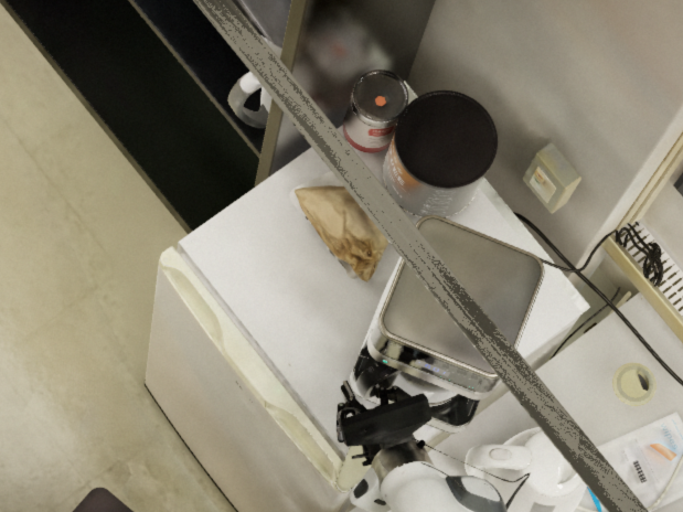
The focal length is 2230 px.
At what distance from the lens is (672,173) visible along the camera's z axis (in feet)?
11.277

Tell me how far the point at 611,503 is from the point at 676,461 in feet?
6.650

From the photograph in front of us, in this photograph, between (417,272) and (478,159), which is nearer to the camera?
(417,272)

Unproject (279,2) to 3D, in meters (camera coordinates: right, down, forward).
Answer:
(-0.092, -0.378, 3.323)

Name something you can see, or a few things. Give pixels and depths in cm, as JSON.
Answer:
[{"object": "white cabinet", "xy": [237, 420], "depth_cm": 374.1}, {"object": "beige disc", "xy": [632, 391], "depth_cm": 369.2}]

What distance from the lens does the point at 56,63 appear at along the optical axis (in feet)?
14.616

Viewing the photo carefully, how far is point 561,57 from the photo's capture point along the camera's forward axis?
3240 millimetres

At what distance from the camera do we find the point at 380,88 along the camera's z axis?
11.509 feet

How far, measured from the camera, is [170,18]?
12.455 feet

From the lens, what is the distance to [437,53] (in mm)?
3640

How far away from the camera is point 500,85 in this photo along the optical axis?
349.9cm

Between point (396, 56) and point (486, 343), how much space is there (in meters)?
1.926

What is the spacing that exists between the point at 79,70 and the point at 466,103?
1209 millimetres

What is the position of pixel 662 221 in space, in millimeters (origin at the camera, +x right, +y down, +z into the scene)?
(516, -56, 3579)

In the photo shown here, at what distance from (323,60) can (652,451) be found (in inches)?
35.14

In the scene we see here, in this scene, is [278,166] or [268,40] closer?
[268,40]

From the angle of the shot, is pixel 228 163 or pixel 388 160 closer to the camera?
pixel 388 160

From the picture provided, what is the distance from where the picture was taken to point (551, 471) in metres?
3.392
